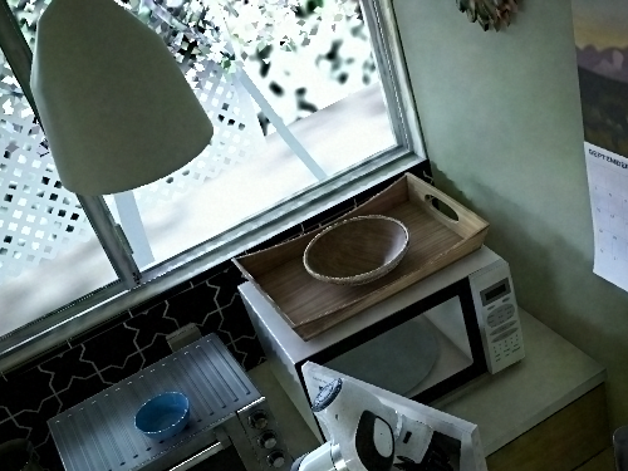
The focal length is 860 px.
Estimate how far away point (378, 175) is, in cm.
227.3
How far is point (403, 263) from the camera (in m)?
1.96
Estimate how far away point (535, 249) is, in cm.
200.3
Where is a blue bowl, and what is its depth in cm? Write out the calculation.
Location: (151, 422)
Edge pixels: (145, 434), (184, 395)
Size in the image = √((184 - 145)² + (434 - 395)²) = 55 px
True size ≈ 11.8 cm
Distance from the camera = focal length · true size / size in the image = 860 · 11.8 / 55 = 184.5 cm
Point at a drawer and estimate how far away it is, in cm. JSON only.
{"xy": [525, 455], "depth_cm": 197.2}
